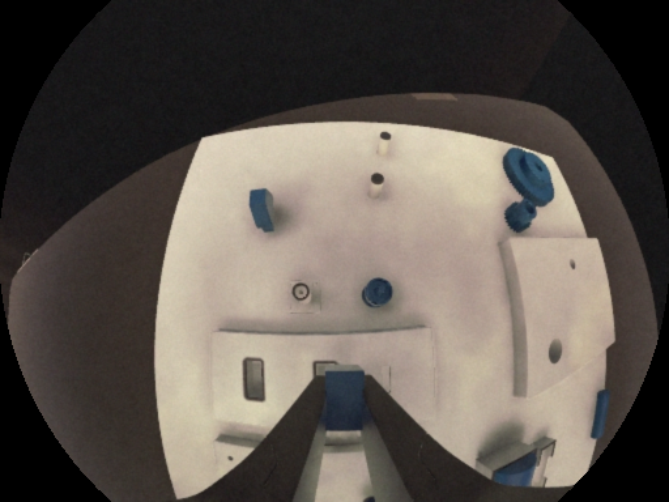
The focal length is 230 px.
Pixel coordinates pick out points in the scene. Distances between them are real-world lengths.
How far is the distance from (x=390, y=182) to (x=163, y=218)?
0.570 feet

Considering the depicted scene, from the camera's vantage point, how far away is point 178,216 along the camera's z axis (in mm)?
140

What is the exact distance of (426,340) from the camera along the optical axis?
105 mm

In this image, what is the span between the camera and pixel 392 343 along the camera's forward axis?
105 millimetres

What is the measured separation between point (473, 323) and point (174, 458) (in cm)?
21.2

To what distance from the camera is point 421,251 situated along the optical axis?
0.430ft

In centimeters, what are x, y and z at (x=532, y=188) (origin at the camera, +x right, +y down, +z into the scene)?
(16.8, -5.3, 14.0)

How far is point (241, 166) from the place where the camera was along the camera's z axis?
0.506ft

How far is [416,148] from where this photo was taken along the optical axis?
6.34 inches

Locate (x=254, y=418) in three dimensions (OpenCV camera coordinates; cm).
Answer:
(-4.0, 8.5, 9.0)

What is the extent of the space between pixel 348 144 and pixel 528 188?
15.5 cm

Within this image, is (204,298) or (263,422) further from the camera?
(204,298)

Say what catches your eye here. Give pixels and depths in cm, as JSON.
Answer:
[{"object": "small blue upright block", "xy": [260, 211], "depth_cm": 11.6}, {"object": "small blue gear", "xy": [519, 211], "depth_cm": 12.6}, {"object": "small blue connector", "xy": [374, 289], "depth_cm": 11.0}]

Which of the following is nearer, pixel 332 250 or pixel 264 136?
pixel 332 250

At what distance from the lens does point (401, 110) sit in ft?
0.62

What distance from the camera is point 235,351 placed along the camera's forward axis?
4.05 inches

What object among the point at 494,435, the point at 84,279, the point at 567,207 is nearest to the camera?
the point at 494,435

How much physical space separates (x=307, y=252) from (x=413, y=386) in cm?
9.2
